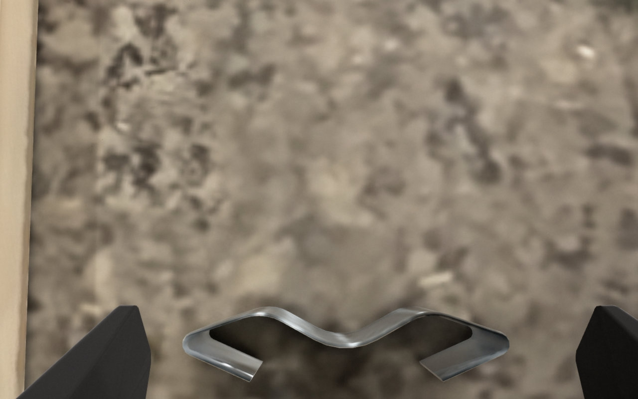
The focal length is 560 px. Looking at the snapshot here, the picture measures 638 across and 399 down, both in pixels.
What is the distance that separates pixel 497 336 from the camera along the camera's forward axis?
109 millimetres

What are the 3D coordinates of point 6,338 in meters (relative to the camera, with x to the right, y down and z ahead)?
(-0.066, 0.029, 0.119)

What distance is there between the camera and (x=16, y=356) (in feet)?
0.402

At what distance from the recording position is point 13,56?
0.412 ft

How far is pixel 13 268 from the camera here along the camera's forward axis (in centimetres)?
12.3

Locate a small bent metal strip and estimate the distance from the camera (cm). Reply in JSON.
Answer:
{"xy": [243, 368], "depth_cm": 11.0}

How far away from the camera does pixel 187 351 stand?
104 mm

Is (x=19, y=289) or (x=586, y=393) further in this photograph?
(x=19, y=289)

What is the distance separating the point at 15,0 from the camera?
0.127 metres

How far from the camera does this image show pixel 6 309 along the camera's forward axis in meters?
0.119

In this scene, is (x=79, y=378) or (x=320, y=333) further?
(x=320, y=333)

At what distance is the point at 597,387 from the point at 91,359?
7.8 centimetres

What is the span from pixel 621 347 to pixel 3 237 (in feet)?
0.387

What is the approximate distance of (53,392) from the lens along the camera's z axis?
0.069 meters

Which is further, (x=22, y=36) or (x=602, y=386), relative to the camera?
(x=22, y=36)

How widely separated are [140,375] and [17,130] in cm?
6.7

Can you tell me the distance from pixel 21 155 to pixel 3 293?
0.031 metres

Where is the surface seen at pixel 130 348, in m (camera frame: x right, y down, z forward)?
(-0.030, 0.024, 0.089)
